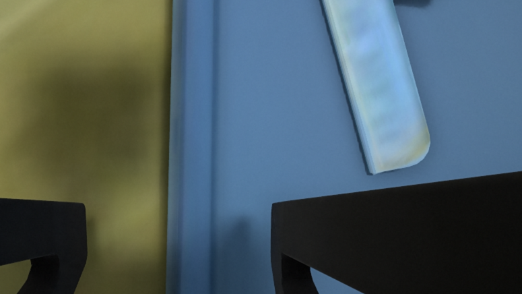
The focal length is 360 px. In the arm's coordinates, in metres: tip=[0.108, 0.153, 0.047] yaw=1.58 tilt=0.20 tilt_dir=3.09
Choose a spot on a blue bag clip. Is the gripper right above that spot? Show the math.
Blue bag clip: at (395, 119)
Where the gripper would land: (188, 209)
Gap right in the image ~ 0.064 m
Gap up in the image ~ 0.028 m
Image right, in the arm's axes = (cos(yaw), sin(yaw)) = (cos(1.58), sin(1.58)) = (-0.009, 1.000)
Image up, in the arm's axes = (-sin(yaw), cos(yaw)) = (-1.000, -0.009)
Move = gap right * image right + gap up * image up = 0.064 * (-0.009, 1.000) + 0.028 * (-1.000, -0.009) = (-0.029, 0.064) m
Goal = tip + move = (0.108, 0.153) + (-0.029, 0.064) = (0.079, 0.217) m
Distance to move = sqrt((-0.029)**2 + 0.064**2) = 0.070 m
Lined up (within 0.02 m)? 0.070 >= 0.02, so no
